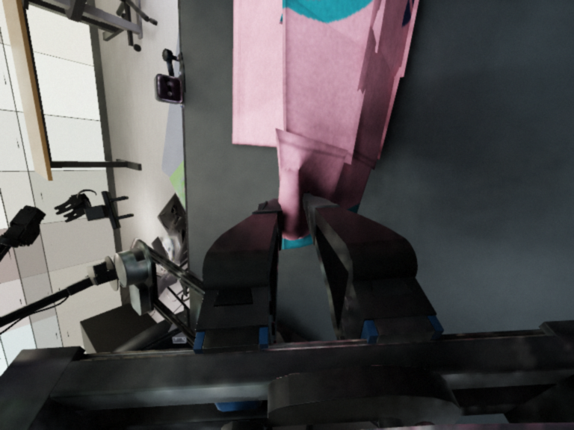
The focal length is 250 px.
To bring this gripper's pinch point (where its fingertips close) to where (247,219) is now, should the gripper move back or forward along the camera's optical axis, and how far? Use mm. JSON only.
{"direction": "back", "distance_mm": 39}

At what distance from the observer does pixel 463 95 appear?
0.726ft

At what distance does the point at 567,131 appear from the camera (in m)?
0.19

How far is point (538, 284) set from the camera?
0.687 feet

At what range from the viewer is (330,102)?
167 mm

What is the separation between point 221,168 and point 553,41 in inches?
16.93

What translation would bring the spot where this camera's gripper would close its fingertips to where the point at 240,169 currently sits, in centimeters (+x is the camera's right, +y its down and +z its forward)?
(-8.5, -7.1, 28.1)

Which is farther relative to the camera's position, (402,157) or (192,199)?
(192,199)

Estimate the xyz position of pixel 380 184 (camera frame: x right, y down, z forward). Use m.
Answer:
(0.107, -0.036, 0.281)

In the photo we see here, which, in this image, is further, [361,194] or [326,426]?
[326,426]

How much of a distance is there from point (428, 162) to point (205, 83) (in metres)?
0.41

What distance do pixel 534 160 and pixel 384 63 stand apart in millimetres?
145

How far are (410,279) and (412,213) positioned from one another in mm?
215

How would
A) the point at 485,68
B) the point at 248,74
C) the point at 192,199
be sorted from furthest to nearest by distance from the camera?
1. the point at 192,199
2. the point at 248,74
3. the point at 485,68

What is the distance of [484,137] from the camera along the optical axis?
0.711ft

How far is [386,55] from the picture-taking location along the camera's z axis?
200mm

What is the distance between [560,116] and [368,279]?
0.775 ft

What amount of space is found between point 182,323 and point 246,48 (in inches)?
26.40

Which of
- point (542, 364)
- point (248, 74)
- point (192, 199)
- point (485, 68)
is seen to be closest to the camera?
point (542, 364)

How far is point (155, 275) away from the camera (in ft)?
2.47

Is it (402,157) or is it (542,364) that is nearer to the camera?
(542,364)

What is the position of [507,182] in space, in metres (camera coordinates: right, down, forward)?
(0.191, -0.028, 0.212)

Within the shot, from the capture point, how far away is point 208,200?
508 mm

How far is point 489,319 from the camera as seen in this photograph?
0.23m

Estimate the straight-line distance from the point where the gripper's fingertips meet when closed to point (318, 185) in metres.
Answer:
0.03

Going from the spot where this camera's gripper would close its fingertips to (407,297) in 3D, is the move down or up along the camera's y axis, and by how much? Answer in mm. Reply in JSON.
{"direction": "down", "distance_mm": 32}

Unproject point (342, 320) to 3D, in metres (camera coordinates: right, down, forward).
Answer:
(0.019, 0.036, 0.083)
